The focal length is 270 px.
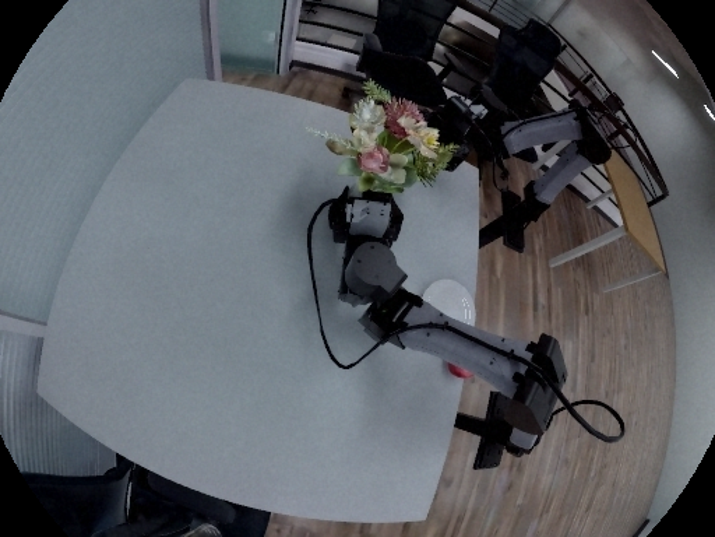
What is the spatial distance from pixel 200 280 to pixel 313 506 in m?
0.522

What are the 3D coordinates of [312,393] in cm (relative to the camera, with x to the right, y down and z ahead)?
(-8.7, 23.9, 47.8)

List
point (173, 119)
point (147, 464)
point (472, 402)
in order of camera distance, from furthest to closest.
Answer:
point (472, 402)
point (173, 119)
point (147, 464)

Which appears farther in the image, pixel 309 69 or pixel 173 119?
pixel 309 69

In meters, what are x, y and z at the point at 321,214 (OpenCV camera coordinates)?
(-0.079, -0.119, 0.588)

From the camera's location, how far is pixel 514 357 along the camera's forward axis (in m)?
0.259

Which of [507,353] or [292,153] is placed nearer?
[507,353]

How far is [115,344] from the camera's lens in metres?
0.388

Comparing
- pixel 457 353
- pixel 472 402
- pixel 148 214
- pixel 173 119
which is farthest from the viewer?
pixel 472 402

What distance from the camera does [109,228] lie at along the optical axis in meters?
0.442

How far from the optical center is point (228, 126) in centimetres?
59.3

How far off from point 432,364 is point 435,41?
186.9cm

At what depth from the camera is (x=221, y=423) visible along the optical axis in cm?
41.4

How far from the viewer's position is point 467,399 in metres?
1.314

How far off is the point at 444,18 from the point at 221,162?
67.39 inches

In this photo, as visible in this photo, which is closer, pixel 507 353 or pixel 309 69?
pixel 507 353

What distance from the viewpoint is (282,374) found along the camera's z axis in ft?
1.558

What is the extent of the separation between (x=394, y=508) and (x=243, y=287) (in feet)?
1.928

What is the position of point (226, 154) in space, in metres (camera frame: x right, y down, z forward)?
(-0.318, -0.278, 0.570)

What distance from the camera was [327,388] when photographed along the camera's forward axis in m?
0.489

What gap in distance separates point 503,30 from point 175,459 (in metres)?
2.356

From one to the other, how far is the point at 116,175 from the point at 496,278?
191.7cm

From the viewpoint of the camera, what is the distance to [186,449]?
374 millimetres
